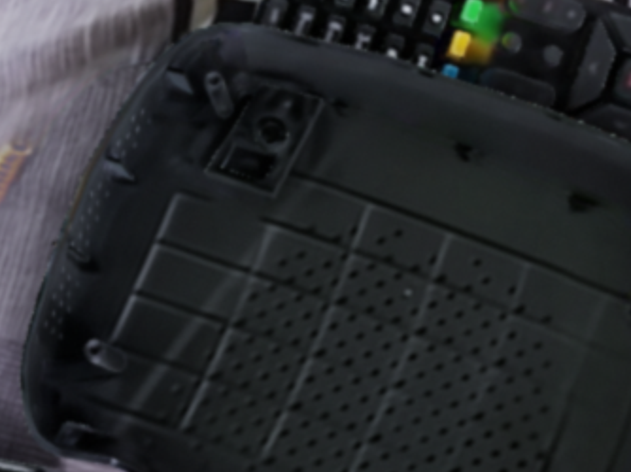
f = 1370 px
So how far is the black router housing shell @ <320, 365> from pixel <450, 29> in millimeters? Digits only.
102
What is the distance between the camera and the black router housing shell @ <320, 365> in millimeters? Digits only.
373
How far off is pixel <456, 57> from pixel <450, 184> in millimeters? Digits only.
36
